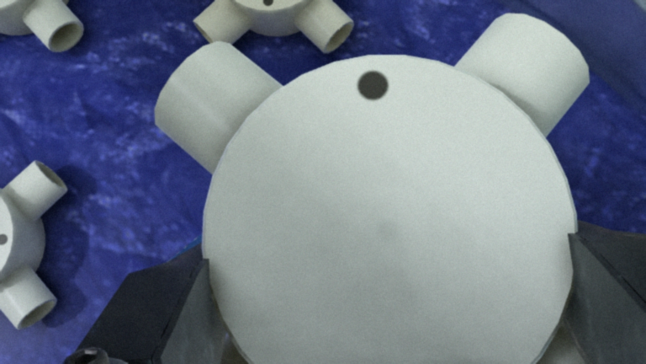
lens-to-surface at 170,93 distance (centimeters)	12.9
the surface at 553,239 distance to camera (centimeters)	10.8
the surface at 449,351 depth from viewpoint (centimeters)	10.6
lens-to-surface at 83,356 distance (centimeters)	7.6
